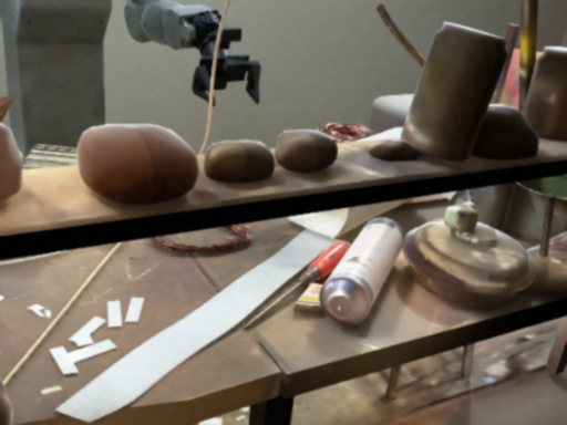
measured depth of the brown jar at (433, 132) = 70.2 centimeters
viewer distance to the spray can at (361, 259) = 84.4 centimeters
camera range to the round lid at (476, 272) = 86.3 centimeters
Distance (the long white strip at (186, 335), the round lid at (476, 272)) = 39.2 centimeters
est. distance the brown jar at (433, 132) to the red screwdriver at (321, 270) = 28.5 centimeters
